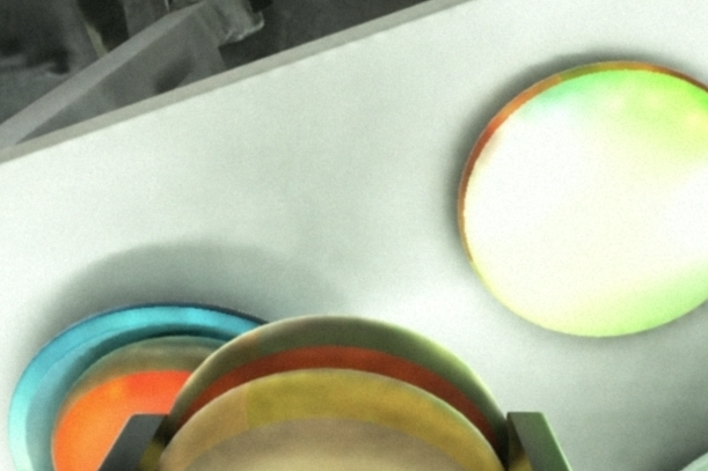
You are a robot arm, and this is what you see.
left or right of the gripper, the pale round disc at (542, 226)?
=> right
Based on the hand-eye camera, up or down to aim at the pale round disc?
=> up
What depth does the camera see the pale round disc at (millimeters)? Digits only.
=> 195
